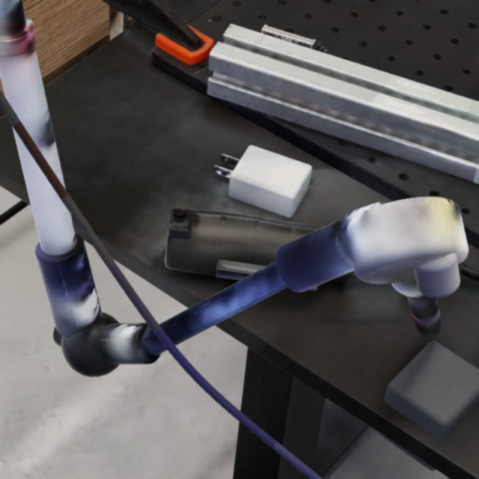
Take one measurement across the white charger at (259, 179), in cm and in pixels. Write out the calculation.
Actual size ≈ 4.0 cm
Edges: (251, 205), (269, 151)
Size in the image = √((269 − 251)² + (205 − 151)²) = 57 px
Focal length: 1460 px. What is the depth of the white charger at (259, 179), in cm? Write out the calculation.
Distance = focal length × actual size / size in the image = 1460 × 4.0 / 57 = 102.5 cm
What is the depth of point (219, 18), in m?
1.112
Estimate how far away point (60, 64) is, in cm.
113.2
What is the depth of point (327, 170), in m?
1.023
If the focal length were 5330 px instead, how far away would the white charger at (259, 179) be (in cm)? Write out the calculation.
Distance = focal length × actual size / size in the image = 5330 × 4.0 / 57 = 374.0 cm
